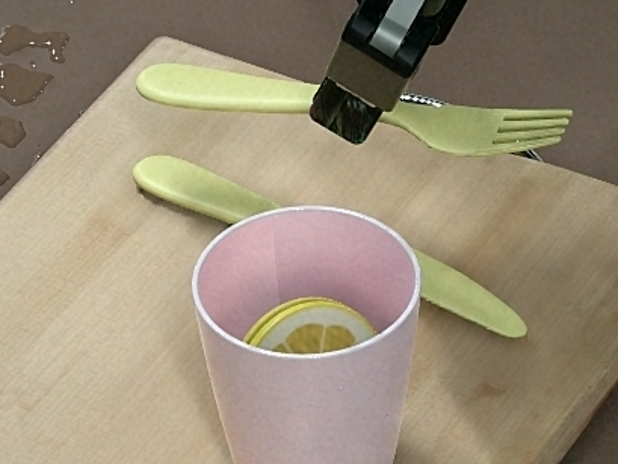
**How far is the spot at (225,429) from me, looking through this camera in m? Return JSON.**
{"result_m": 1.27}

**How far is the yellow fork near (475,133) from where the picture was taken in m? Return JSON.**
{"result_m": 1.35}

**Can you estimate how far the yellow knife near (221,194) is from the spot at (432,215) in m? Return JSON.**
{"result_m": 0.08}

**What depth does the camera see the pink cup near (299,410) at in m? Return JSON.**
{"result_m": 1.24}

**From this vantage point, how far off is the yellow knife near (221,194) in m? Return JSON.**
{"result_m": 1.40}

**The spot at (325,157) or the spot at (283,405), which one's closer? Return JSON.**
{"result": "spot at (283,405)"}

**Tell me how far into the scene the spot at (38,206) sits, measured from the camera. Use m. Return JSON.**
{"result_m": 1.41}

